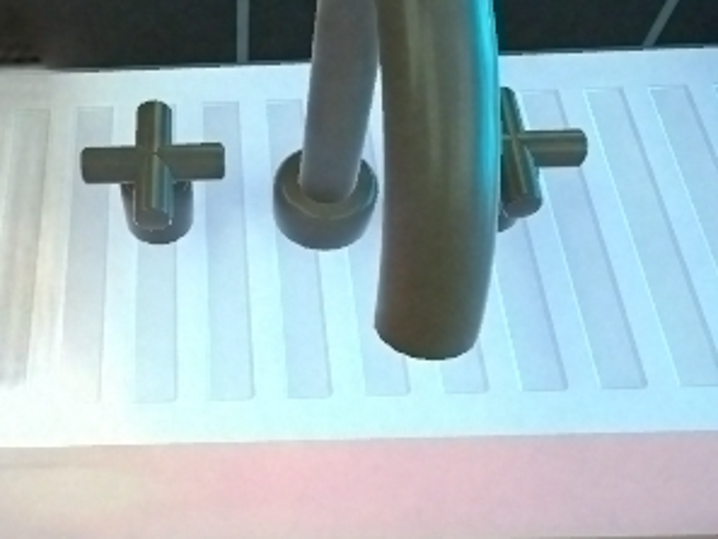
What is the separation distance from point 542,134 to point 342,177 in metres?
0.048

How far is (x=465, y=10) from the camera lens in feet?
0.339

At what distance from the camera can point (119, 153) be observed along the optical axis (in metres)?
0.191

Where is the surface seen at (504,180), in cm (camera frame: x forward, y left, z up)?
(20.3, -3.2, 2.0)

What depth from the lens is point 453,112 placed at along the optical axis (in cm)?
10.1

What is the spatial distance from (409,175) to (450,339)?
0.022 m

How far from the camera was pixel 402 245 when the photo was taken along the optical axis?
0.105 metres

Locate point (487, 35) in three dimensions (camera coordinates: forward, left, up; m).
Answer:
(0.105, -0.014, 0.027)

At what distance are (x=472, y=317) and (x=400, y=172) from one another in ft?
0.068

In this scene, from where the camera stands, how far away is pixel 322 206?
205mm

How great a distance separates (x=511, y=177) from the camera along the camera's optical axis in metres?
0.202

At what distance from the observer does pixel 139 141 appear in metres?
0.196

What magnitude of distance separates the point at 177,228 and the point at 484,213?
118mm

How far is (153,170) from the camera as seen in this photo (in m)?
0.190

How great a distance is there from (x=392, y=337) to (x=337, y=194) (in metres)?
0.096

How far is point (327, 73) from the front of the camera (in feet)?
0.569

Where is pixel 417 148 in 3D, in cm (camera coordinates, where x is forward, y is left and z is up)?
(10.2, -0.6, 1.4)
